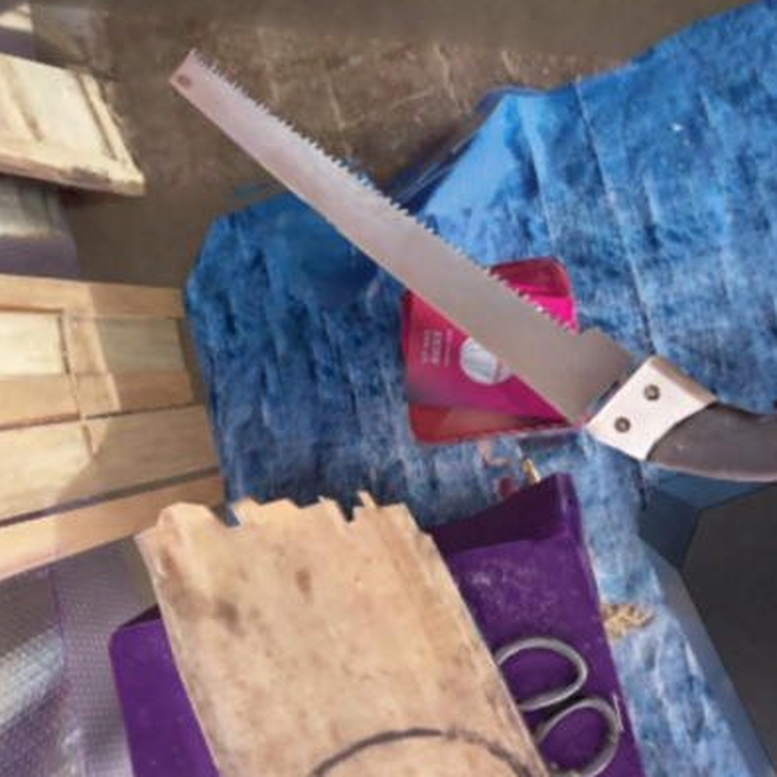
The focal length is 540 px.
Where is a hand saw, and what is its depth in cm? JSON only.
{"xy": [501, 334], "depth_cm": 36.5}
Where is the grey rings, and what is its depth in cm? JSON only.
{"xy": [551, 720], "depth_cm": 44.3}
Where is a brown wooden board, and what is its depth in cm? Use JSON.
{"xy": [391, 710], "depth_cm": 40.7}
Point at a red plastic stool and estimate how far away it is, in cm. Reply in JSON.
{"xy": [438, 426], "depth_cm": 75.1}
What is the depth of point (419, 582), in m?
0.413
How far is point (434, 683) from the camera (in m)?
0.406
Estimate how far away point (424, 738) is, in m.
0.403
